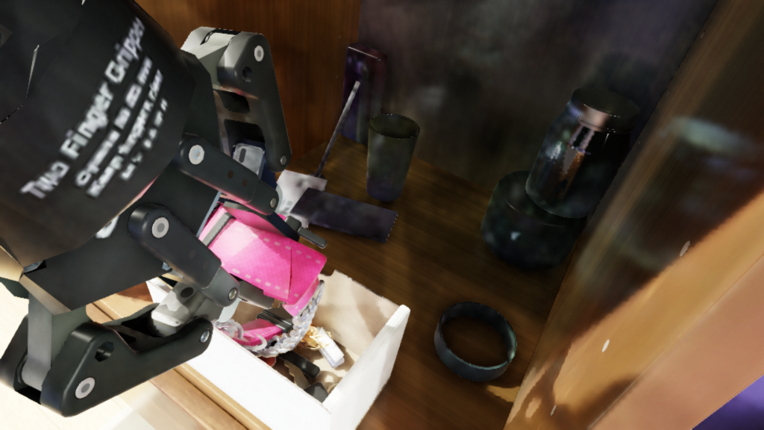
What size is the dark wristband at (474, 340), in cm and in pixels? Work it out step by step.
Physical size ≈ 6.2 cm
Edges: (438, 323), (511, 359)
Size in pixels = √((511 − 438)² + (359 − 323)²) = 81 px
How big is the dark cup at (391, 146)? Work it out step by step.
Physical size ≈ 9.8 cm
Edges: (387, 201), (395, 114)
Size in pixels = √((395 − 387)² + (201 − 114)²) = 87 px
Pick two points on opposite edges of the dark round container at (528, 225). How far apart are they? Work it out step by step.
Physical size ≈ 9.6 cm
Edges: (490, 195), (567, 256)
Size in pixels = √((567 − 490)² + (256 − 195)²) = 98 px
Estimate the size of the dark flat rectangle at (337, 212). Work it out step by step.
Physical size ≈ 10.5 cm
Edges: (297, 201), (391, 227)
Size in pixels = √((391 − 297)² + (227 − 201)²) = 98 px
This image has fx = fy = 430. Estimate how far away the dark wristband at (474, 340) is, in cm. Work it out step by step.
Depth = focal length × physical size ÷ size in pixels = 430 × 6.2 ÷ 81 = 32.9 cm
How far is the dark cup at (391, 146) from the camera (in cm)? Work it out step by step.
Depth = focal length × physical size ÷ size in pixels = 430 × 9.8 ÷ 87 = 48.4 cm
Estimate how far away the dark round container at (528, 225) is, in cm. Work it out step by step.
Depth = focal length × physical size ÷ size in pixels = 430 × 9.6 ÷ 98 = 42.1 cm
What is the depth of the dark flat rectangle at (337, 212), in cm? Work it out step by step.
Depth = focal length × physical size ÷ size in pixels = 430 × 10.5 ÷ 98 = 46.1 cm
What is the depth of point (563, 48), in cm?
41.7
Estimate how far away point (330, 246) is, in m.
0.428
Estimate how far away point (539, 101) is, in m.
0.455
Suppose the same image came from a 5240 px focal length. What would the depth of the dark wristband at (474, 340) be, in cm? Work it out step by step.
Depth = focal length × physical size ÷ size in pixels = 5240 × 6.2 ÷ 81 = 401.1 cm
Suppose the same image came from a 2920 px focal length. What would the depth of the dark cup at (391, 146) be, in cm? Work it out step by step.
Depth = focal length × physical size ÷ size in pixels = 2920 × 9.8 ÷ 87 = 328.9 cm
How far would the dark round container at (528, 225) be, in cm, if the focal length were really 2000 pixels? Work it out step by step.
Depth = focal length × physical size ÷ size in pixels = 2000 × 9.6 ÷ 98 = 195.9 cm
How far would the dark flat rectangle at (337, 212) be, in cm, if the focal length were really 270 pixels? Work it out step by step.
Depth = focal length × physical size ÷ size in pixels = 270 × 10.5 ÷ 98 = 28.9 cm
